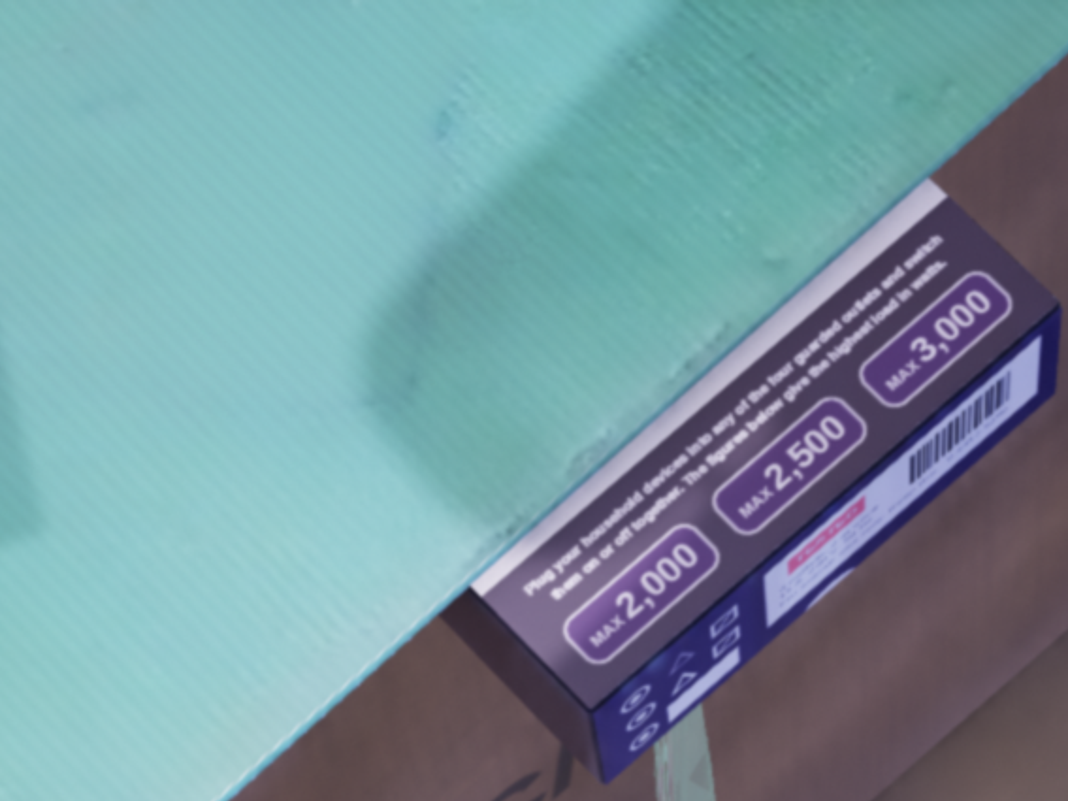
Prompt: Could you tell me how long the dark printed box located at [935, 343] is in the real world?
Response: 14.2 cm.

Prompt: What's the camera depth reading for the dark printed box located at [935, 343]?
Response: 103.8 cm.

